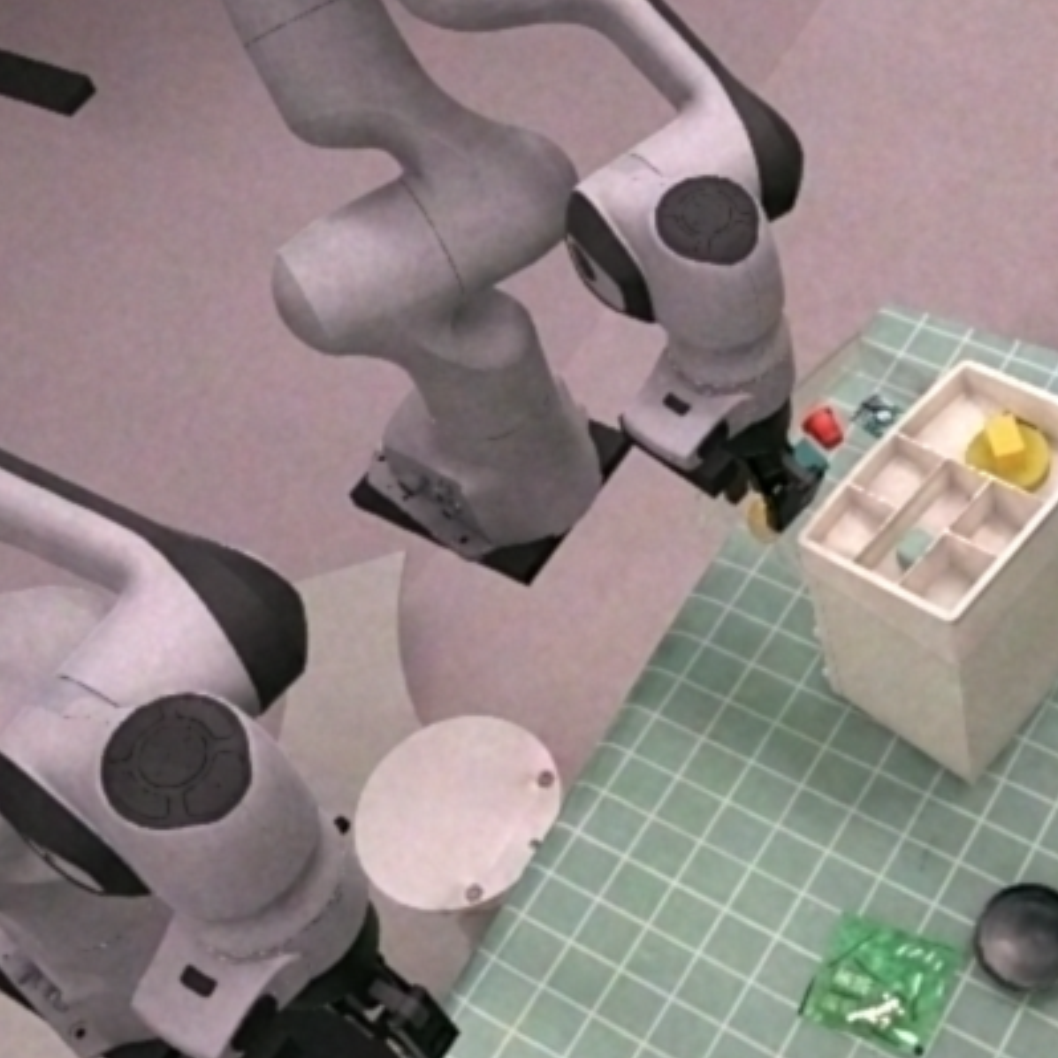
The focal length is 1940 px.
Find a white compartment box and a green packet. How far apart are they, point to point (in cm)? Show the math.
White compartment box: pixel (1046, 566), depth ~ 146.4 cm
Green packet: pixel (876, 1000), depth ~ 145.1 cm
Offset across the image ~ 34.7 cm
Depth offset = 146.4 - 145.1 = 1.3 cm
Distance = sqrt(offset across the image**2 + depth offset**2) = sqrt(34.7**2 + 1.3**2) = 34.7 cm
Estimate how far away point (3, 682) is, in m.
1.251
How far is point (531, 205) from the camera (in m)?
1.511
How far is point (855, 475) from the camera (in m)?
1.489
